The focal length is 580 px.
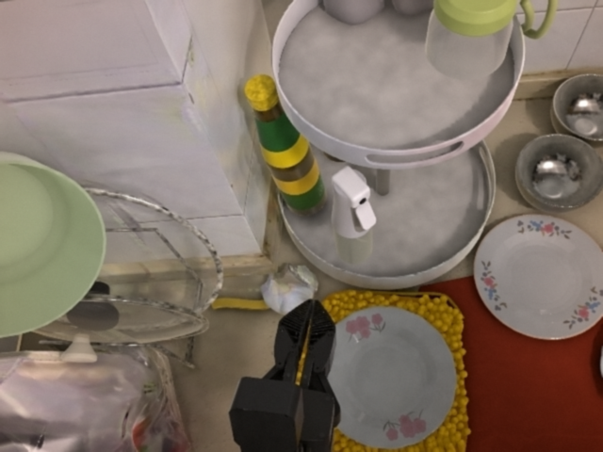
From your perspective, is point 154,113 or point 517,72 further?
point 517,72

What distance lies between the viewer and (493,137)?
862mm

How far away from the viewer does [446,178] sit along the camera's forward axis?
823 mm

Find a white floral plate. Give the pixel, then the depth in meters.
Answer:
(533, 273), 0.765 meters

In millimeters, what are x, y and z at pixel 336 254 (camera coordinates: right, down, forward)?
(48, 39, 794)

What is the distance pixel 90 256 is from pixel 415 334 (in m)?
0.406

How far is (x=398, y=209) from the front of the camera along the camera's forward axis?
31.95 inches

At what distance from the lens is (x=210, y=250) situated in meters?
0.646

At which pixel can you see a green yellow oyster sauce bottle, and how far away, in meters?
(281,144), 0.656 meters

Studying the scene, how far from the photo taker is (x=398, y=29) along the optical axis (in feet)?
2.010

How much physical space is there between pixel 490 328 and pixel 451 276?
3.28 inches

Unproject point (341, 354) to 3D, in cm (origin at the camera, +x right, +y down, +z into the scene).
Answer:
(5.1, 16.3, 73.7)

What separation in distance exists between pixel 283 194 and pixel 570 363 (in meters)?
0.419

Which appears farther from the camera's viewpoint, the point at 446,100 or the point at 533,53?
the point at 533,53

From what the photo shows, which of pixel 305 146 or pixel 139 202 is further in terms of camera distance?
pixel 305 146

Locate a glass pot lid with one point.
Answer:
(138, 316)

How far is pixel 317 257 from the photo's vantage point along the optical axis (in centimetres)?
75.1

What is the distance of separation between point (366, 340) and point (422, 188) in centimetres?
23.1

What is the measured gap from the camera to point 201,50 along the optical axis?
49.7cm

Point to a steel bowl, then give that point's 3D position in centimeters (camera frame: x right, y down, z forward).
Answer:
[566, 173], at (37.3, -7.3, 81.4)

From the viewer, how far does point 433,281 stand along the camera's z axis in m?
0.781
